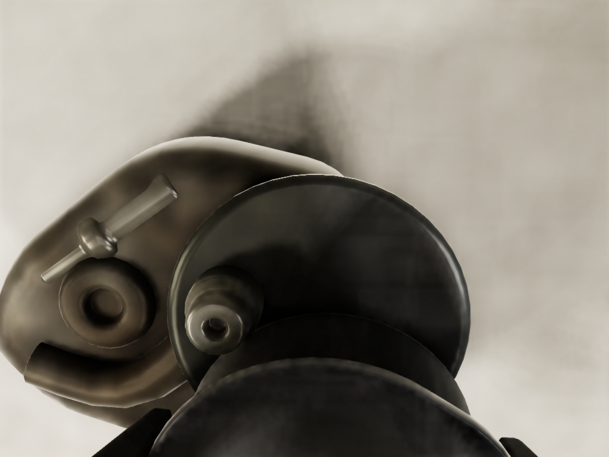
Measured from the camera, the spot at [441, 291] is ten centimetres away.
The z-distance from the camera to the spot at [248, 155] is eleven centimetres.
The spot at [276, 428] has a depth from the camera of nine centimetres.
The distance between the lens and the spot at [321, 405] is eight centimetres.
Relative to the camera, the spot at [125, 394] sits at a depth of eleven centimetres.
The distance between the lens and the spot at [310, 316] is ten centimetres.
